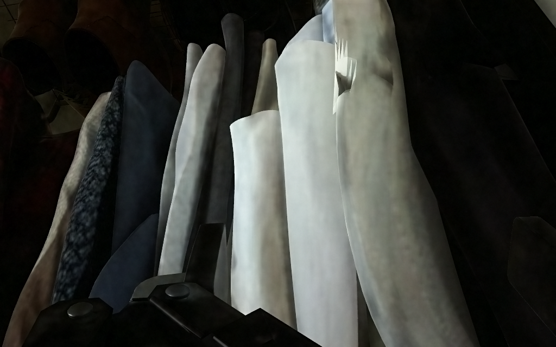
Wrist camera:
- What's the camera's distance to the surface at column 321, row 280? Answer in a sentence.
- The distance between the lens and the surface at column 321, row 280 is 32.3 centimetres.
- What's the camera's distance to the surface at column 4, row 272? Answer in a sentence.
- The distance between the lens and the surface at column 4, row 272 is 48.5 centimetres.
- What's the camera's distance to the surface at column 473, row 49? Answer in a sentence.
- The distance between the lens and the surface at column 473, row 49 is 34.4 centimetres.
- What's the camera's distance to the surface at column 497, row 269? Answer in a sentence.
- The distance between the lens and the surface at column 497, row 269 is 23.7 centimetres.
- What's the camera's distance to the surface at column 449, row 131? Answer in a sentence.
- The distance between the lens and the surface at column 449, row 131 is 27.1 centimetres.
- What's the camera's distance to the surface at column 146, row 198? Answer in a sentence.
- The distance between the lens and the surface at column 146, row 198 is 44.7 centimetres.
